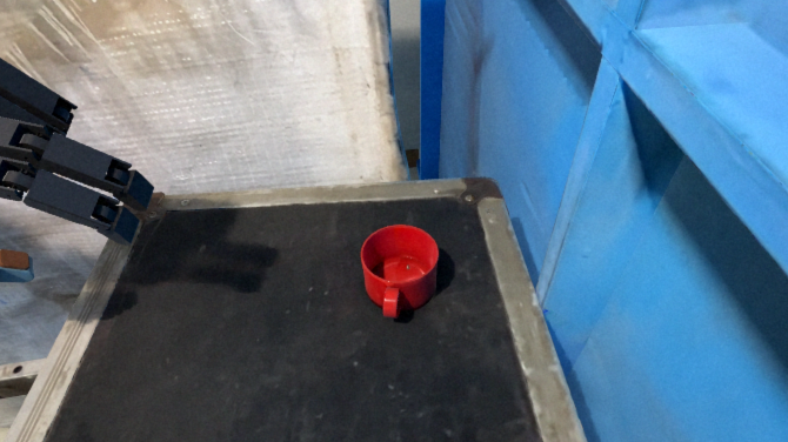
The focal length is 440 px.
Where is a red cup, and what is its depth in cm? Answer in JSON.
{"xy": [401, 282], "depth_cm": 39.4}
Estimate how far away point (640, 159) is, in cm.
29.9
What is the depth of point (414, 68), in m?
1.45
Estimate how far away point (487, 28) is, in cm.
77.3
